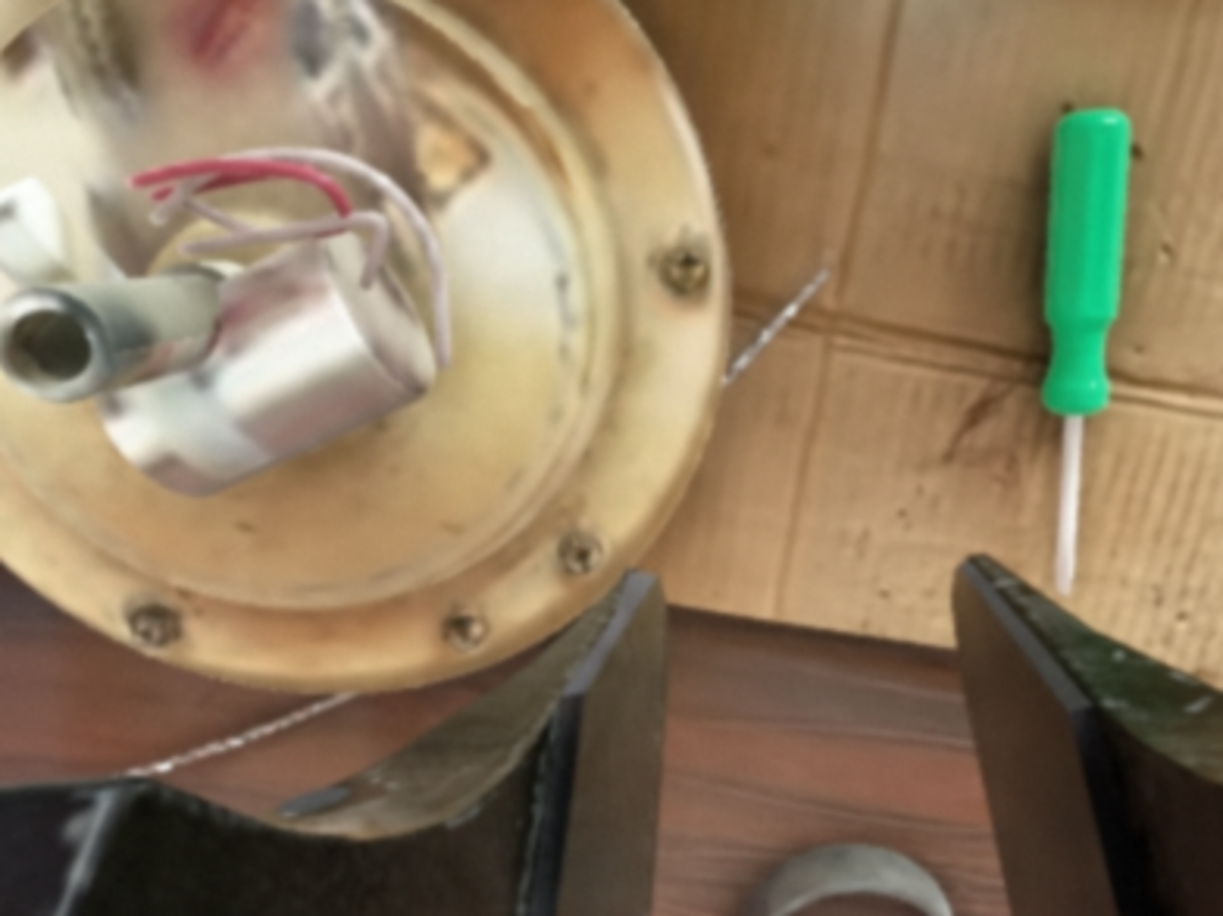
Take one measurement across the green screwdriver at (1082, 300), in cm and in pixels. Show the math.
Physical span ~ 12.5 cm
Edges: (1067, 593), (1092, 109)
Span in the image = sqrt((1092 - 1067)**2 + (593 - 109)**2) = 485 px
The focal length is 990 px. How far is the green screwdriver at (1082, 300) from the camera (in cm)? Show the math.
Distance = focal length * physical span / span in the image = 990 * 12.5 / 485 = 25.5 cm
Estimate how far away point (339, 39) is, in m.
0.182
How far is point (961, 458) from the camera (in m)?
0.276
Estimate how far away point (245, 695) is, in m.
0.288
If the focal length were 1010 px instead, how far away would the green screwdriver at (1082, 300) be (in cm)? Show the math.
Distance = focal length * physical span / span in the image = 1010 * 12.5 / 485 = 26.0 cm
